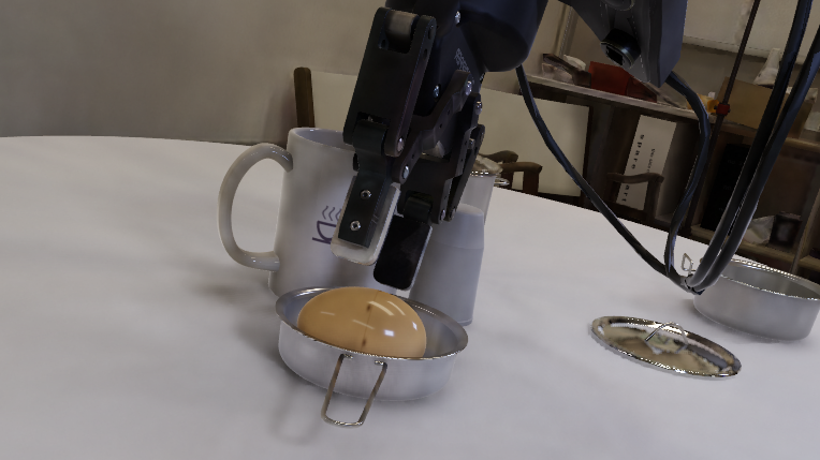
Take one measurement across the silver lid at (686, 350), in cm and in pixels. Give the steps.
Actual size ≈ 10.0 cm
Opposite edges: (593, 320), (741, 369)
Apparent size = √((741 - 593)² + (369 - 320)²) = 156 px
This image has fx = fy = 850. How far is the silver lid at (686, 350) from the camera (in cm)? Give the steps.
Distance from the camera = focal length · actual size / apparent size = 850 · 10.0 / 156 = 54.5 cm
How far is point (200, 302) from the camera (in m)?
0.483
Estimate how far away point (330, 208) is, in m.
0.484
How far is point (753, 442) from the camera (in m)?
0.448
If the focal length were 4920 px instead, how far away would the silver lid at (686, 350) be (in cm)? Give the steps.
Distance from the camera = focal length · actual size / apparent size = 4920 · 10.0 / 156 = 315.4 cm
